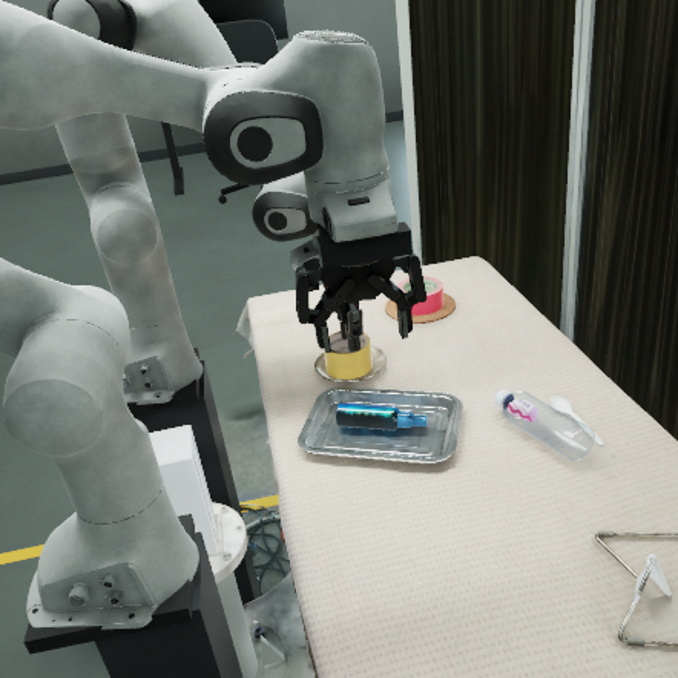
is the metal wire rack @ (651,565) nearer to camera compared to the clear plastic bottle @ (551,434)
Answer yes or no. yes
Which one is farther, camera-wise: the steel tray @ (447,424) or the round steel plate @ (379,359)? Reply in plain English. Probably the round steel plate.
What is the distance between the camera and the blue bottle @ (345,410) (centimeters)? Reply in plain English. Depth: 115.9 cm.
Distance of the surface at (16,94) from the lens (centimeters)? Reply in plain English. 58.3 cm.
